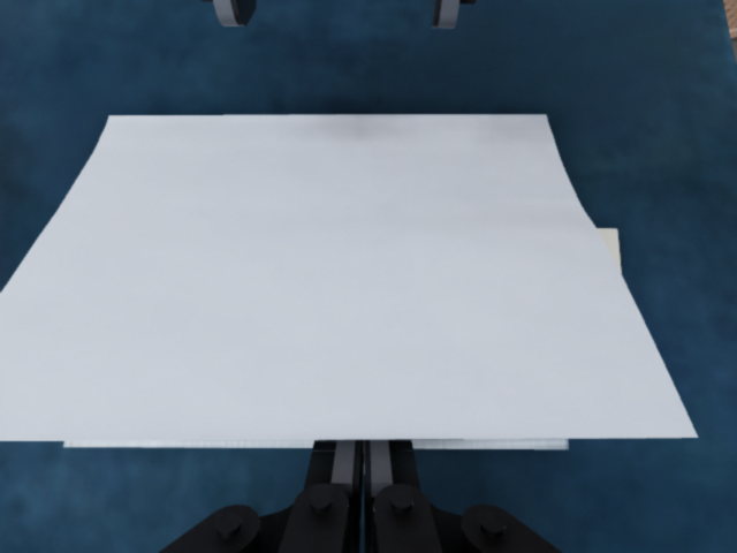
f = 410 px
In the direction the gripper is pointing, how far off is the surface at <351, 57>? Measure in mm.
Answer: 137
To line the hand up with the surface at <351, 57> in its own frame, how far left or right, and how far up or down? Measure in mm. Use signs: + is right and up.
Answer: [-8, +140]
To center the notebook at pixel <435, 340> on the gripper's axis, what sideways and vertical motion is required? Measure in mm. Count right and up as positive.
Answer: [+22, +31]
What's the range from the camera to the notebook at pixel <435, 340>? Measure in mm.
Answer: 125
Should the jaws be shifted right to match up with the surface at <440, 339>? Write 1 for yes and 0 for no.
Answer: 1
